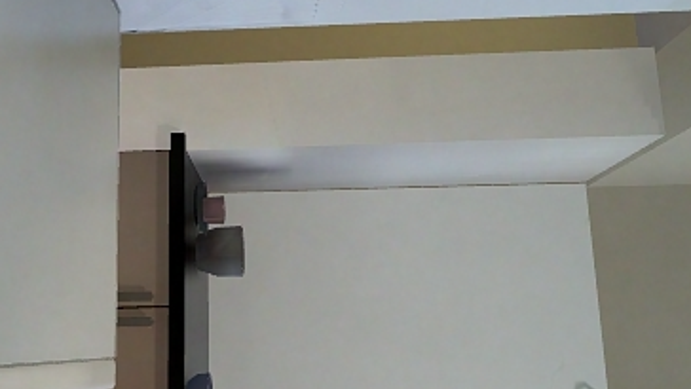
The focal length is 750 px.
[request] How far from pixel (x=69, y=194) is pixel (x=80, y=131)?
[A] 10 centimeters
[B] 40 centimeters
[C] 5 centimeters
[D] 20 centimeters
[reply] [A] 10 centimeters
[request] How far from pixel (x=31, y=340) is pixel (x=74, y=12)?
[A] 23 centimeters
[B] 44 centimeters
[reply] [B] 44 centimeters
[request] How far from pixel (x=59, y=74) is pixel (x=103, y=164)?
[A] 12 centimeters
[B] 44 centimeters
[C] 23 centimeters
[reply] [C] 23 centimeters
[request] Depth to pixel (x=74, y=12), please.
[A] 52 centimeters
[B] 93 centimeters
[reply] [B] 93 centimeters
